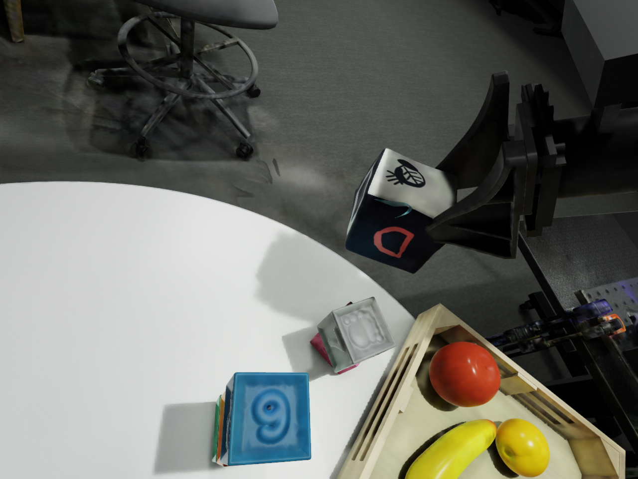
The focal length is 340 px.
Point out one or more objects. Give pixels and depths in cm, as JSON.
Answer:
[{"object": "yellow orange toy fruit", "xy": [516, 439], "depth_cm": 40.5}, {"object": "yellow banana", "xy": [455, 444], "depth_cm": 38.4}, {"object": "swivel chair", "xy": [266, 13], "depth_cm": 109.1}, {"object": "grey cube", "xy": [357, 336], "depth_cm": 34.0}, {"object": "blue cube", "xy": [250, 408], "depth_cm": 23.1}, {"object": "soft toy block", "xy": [400, 241], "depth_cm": 31.4}]

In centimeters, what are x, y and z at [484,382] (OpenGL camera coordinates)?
(19.0, -16.4, -39.2)

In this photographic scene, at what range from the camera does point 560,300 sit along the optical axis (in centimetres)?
54.9

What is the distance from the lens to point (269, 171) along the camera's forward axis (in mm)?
1522

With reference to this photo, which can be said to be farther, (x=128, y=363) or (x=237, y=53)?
(x=237, y=53)

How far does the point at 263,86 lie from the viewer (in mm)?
1800

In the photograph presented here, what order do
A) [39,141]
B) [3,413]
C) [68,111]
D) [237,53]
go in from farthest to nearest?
[237,53]
[68,111]
[39,141]
[3,413]

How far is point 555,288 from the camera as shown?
0.559m

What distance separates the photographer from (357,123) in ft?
6.238

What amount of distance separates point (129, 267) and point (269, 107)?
150.2 centimetres

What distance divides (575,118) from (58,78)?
179.8 cm

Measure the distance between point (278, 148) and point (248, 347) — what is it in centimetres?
133.1

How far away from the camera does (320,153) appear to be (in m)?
1.686

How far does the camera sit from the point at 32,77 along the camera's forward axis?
1362mm

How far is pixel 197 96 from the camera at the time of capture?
4.119ft

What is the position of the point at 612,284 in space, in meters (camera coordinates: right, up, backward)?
(0.509, -0.077, -0.594)

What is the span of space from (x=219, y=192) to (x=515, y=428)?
1.231 metres

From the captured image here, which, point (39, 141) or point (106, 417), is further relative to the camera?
point (39, 141)
